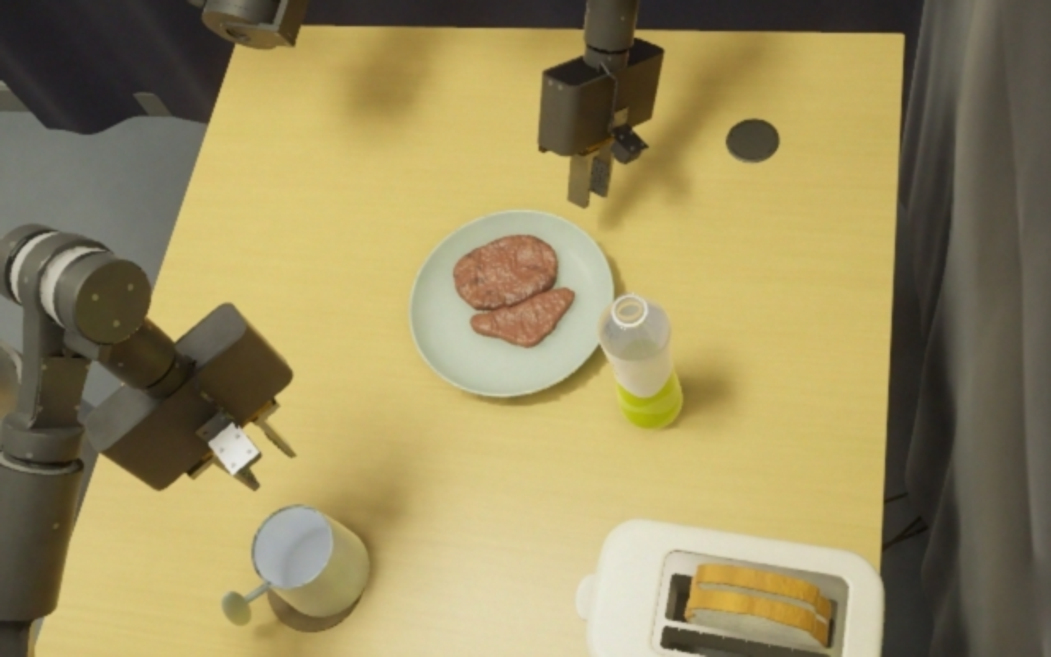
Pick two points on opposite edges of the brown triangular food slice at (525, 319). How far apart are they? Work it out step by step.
Physical size ~ 5.1 cm
Opposite edges: (520, 302), (534, 346)
Size in pixels = sqrt((534 - 520)**2 + (346 - 302)**2) = 46 px
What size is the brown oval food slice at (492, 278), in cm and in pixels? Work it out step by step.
Physical size ~ 11.3 cm
Opposite edges: (458, 294), (554, 250)
Size in pixels = sqrt((554 - 458)**2 + (294 - 250)**2) = 106 px
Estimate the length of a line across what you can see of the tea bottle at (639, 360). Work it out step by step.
Physical size ~ 5.4 cm
Opposite edges: (612, 369), (669, 351)
Size in pixels = sqrt((669 - 612)**2 + (369 - 351)**2) = 60 px
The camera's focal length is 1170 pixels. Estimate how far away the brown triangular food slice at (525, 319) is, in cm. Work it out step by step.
Depth = focal length * physical size / size in pixels = 1170 * 5.1 / 46 = 129.7 cm
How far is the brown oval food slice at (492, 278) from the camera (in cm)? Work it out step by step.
Depth = focal length * physical size / size in pixels = 1170 * 11.3 / 106 = 124.7 cm
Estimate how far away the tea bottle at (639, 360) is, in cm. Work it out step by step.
Depth = focal length * physical size / size in pixels = 1170 * 5.4 / 60 = 105.3 cm
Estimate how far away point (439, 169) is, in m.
1.35
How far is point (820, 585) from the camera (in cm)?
90.4
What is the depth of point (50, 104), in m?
2.40
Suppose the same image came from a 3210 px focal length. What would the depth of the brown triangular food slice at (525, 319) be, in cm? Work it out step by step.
Depth = focal length * physical size / size in pixels = 3210 * 5.1 / 46 = 355.9 cm
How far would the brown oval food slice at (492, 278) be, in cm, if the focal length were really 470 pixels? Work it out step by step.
Depth = focal length * physical size / size in pixels = 470 * 11.3 / 106 = 50.1 cm
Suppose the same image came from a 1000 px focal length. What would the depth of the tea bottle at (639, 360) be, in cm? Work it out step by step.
Depth = focal length * physical size / size in pixels = 1000 * 5.4 / 60 = 90.0 cm
